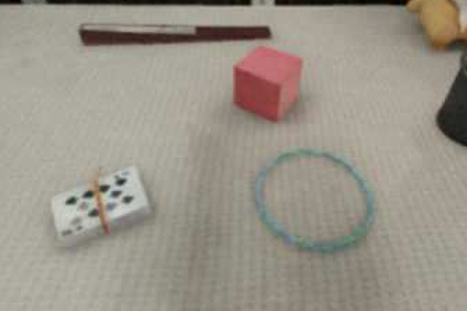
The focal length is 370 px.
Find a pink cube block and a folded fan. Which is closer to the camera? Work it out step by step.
Pink cube block: at (275, 84), depth ≈ 46.1 cm
Folded fan: at (137, 35), depth ≈ 63.0 cm
Compare the depths: 46.1 < 63.0
Closer to the camera: pink cube block
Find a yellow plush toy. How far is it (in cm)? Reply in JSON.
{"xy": [462, 2], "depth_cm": 60.8}
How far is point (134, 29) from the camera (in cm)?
63.4
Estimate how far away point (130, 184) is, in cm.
39.6
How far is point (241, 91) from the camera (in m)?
0.501
